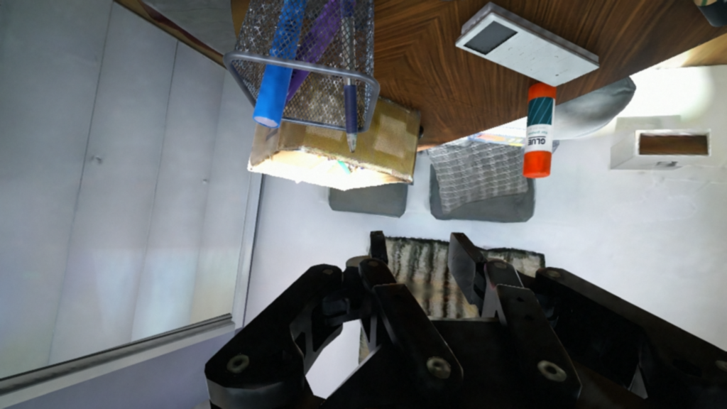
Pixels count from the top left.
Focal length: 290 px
Distance from the spot at pixel [664, 321] to the mesh pen holder @ [361, 8] in cm?
Answer:
27.4
i need the depth for the white remote @ [537, 48]
(Unit: cm)
Answer:
25.5
Depth reading at the glue stick @ [540, 111] in cm?
Answer:
32.7
Now find how far the spot at pixel [242, 341] is from the spot at pixel [261, 109]. (Unit: cm)
Answer:
16.2
